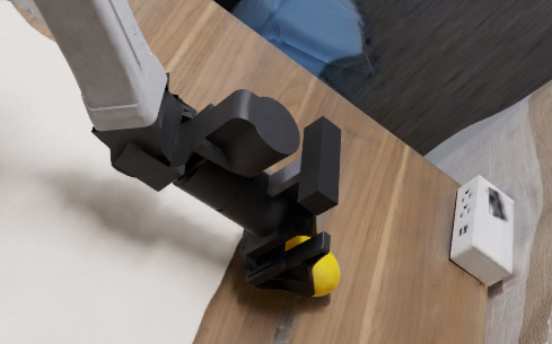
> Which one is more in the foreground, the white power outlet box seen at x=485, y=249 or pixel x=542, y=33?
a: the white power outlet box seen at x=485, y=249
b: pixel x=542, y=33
a
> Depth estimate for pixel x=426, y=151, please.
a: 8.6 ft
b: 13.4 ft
a
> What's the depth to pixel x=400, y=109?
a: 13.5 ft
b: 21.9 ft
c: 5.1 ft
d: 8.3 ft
d
